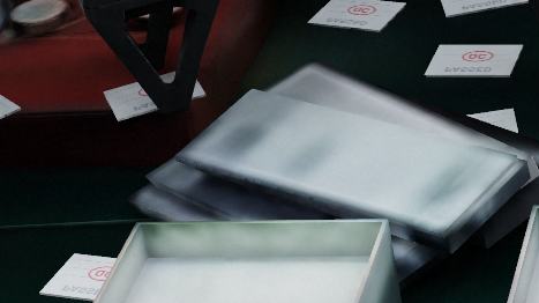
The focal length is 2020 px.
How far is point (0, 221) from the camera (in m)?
1.002
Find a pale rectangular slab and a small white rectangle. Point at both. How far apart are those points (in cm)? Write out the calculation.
Pale rectangular slab: pixel (416, 196), depth ≈ 88.9 cm
Small white rectangle: pixel (503, 59), depth ≈ 106.3 cm
Difference across the image ≈ 9.3 cm
Depth difference = 106.3 − 88.9 = 17.4 cm
Distance = √(difference across the image² + depth difference²) = √(9.3² + 17.4²) = 19.7 cm
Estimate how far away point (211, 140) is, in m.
0.959
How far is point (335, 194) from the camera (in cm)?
90.3
